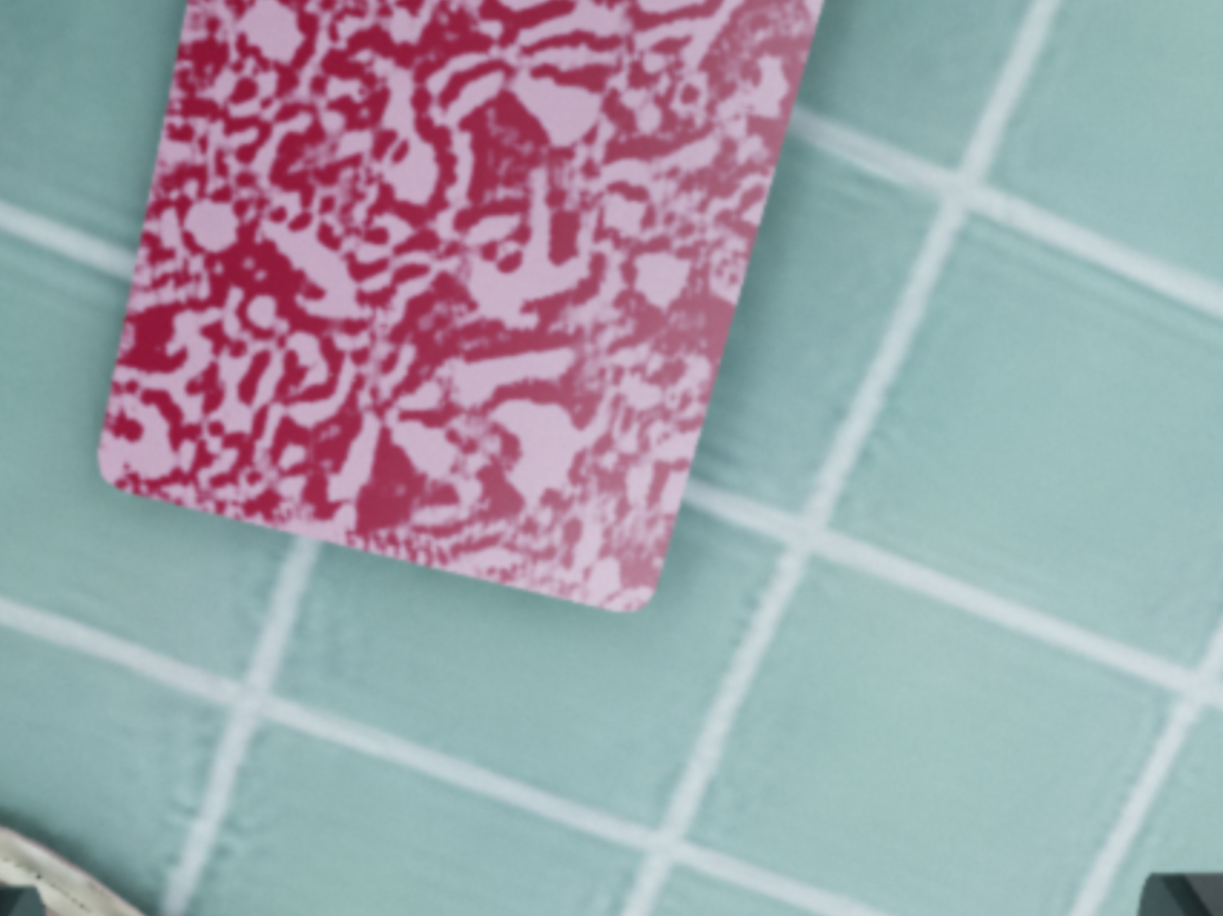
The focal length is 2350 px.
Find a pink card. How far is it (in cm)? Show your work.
Location: (354, 170)
Endpoints: (183, 24), (775, 168)
Span in the image = sqrt((775 - 183)^2 + (168 - 24)^2) = 609 px
Real span: about 5.7 cm
Distance from the camera = focal length * real span / span in the image = 2350 * 5.7 / 609 = 22.0 cm
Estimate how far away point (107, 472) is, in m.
0.233
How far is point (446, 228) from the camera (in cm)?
22.7
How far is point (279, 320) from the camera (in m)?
0.229
